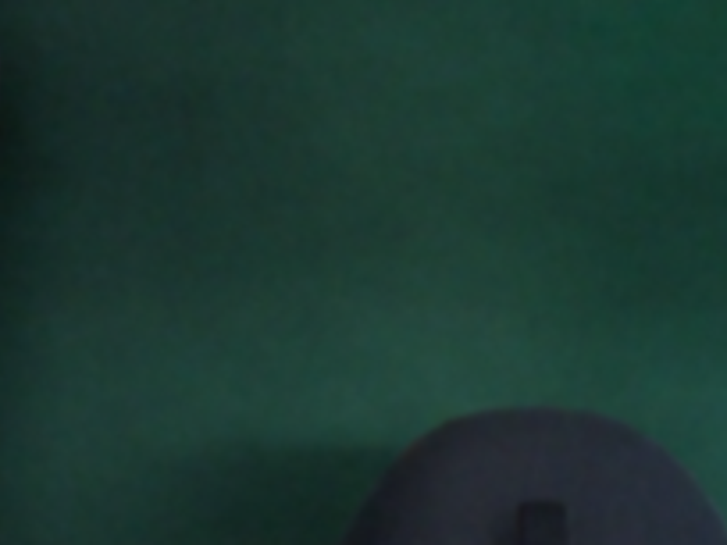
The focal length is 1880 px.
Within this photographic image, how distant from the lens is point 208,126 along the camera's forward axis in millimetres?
284

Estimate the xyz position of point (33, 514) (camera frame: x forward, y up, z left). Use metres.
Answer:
(0.269, -0.034, 0.047)

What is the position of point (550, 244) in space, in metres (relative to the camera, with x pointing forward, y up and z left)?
(0.276, 0.004, -0.028)

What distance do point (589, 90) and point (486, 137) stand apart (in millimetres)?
17

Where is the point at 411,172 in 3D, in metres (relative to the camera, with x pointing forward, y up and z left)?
(0.280, 0.015, -0.007)

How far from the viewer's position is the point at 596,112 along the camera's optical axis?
11.08 inches

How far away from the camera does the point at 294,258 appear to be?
277mm

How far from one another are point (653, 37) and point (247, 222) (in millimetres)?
68

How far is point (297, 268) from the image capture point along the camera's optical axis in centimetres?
27.7

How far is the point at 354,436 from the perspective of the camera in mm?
269

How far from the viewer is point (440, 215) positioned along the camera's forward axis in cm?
27.8

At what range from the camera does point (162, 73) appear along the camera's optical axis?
287mm

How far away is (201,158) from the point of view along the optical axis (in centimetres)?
28.3

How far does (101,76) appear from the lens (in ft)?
0.943
